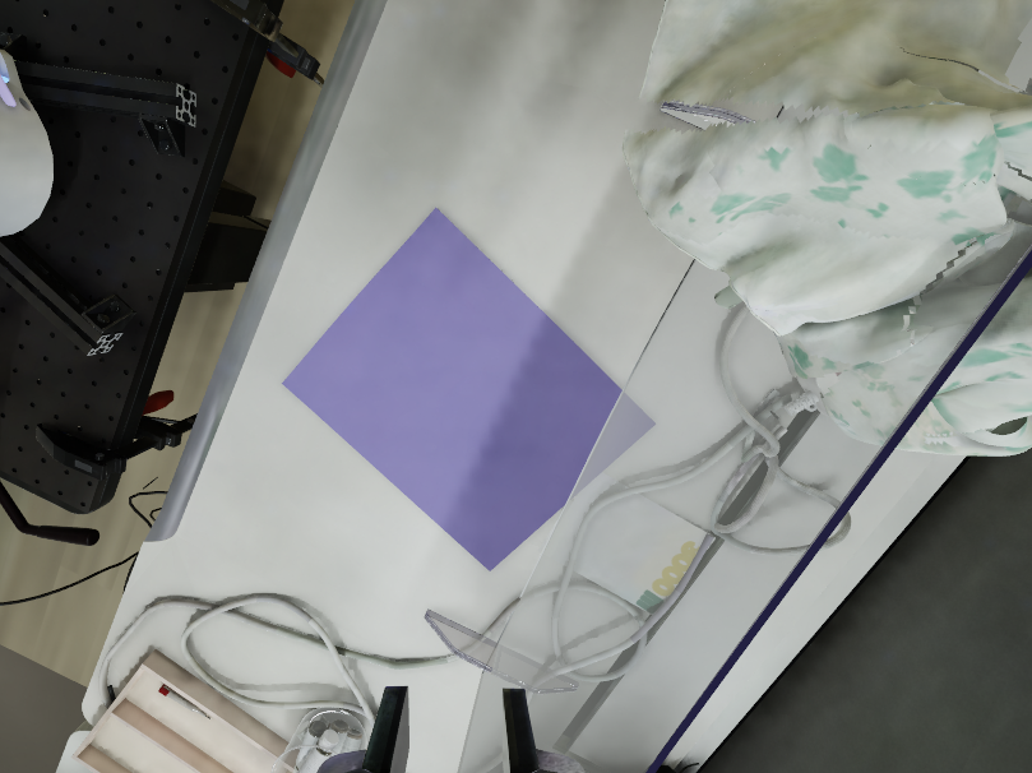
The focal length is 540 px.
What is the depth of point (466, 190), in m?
0.543
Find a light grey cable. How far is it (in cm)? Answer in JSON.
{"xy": [102, 690], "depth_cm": 74.1}
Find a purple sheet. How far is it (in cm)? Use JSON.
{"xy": [496, 439], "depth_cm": 60.2}
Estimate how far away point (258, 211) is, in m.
1.280
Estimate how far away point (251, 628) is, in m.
0.703
